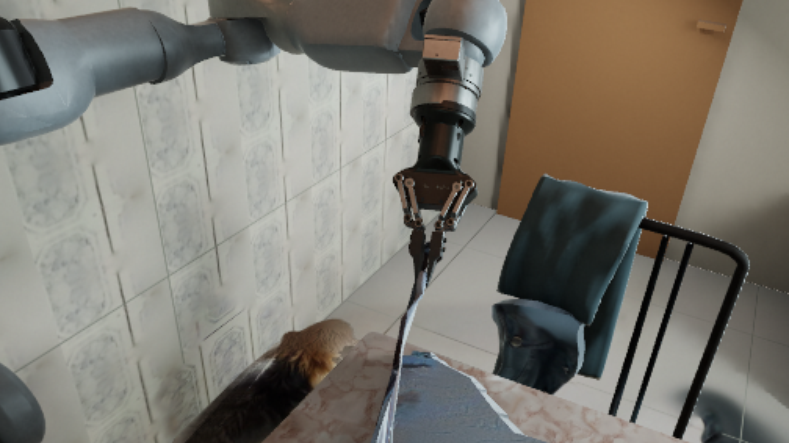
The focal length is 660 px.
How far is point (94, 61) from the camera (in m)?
0.738
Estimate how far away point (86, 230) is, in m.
1.371
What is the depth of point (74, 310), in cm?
140.2
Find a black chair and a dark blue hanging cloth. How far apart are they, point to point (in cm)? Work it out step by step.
Black chair: pixel (703, 367), depth ~ 132.8 cm
Dark blue hanging cloth: pixel (589, 241), depth ~ 125.2 cm
Offset in the image plane ~ 34.6 cm
Depth offset = 132.8 - 125.2 = 7.6 cm
Total distance = sqrt(offset in the image plane**2 + depth offset**2) = sqrt(34.6**2 + 7.6**2) = 35.4 cm
